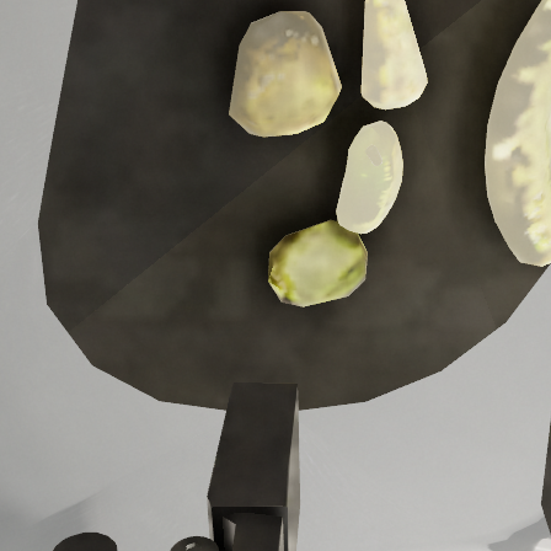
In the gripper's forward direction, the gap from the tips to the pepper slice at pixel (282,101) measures 93 millimeters.
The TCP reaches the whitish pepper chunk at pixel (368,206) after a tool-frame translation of 3 millimeters to the left, 13 millimeters down and 105 millimeters forward.
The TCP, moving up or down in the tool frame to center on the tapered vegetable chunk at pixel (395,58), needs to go 21 millimeters up.
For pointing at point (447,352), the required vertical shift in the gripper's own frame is down.
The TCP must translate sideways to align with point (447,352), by 22 millimeters to the right.
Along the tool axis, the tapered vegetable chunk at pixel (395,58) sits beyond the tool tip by 99 millimeters.
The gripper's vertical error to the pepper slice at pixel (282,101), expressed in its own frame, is 14 millimeters up.
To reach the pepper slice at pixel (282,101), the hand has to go left.
